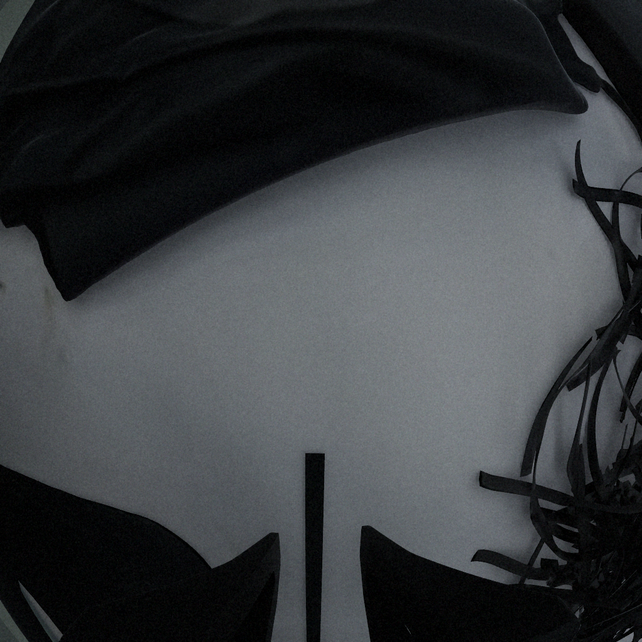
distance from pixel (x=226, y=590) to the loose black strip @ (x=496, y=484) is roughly 5.1 inches
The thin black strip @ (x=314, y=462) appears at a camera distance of 4.8 inches.
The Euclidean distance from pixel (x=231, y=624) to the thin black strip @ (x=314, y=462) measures 3.4 inches.
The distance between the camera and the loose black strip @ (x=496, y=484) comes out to 4.7 inches.
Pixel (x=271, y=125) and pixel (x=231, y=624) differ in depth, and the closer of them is pixel (x=231, y=624).
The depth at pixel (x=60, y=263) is 4.3 inches.
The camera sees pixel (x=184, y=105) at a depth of 3.4 inches.
